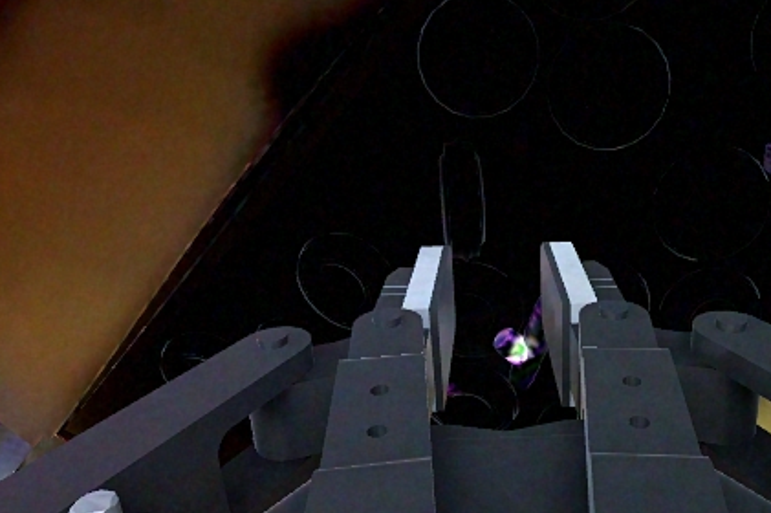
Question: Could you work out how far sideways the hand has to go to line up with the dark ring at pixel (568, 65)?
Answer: right 0.032 m

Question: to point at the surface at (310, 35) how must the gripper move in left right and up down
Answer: left 0.080 m, up 0.049 m

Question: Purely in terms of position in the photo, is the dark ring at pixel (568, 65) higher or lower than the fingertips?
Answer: higher

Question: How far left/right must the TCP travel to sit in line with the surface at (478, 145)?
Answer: left 0.005 m

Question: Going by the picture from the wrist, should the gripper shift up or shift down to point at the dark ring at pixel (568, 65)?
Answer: up

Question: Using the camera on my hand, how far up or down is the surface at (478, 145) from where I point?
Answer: up 0.003 m

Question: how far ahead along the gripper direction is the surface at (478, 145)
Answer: 0.153 m

